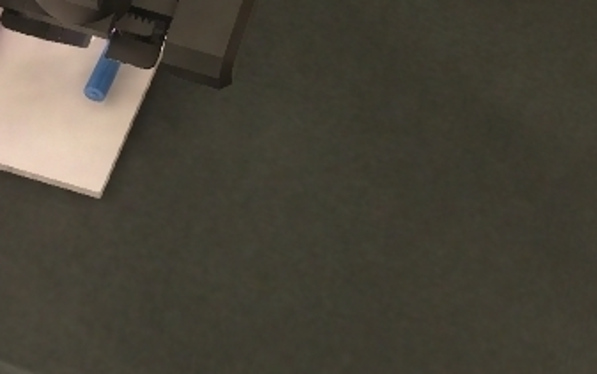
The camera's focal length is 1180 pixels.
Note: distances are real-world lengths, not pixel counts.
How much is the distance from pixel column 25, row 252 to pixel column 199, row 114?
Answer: 14.7cm
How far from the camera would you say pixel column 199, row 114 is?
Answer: 76.6cm
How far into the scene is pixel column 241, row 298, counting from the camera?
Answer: 69.9cm
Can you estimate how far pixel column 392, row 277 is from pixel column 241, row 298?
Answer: 9.3cm
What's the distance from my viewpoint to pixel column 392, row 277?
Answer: 71.8cm
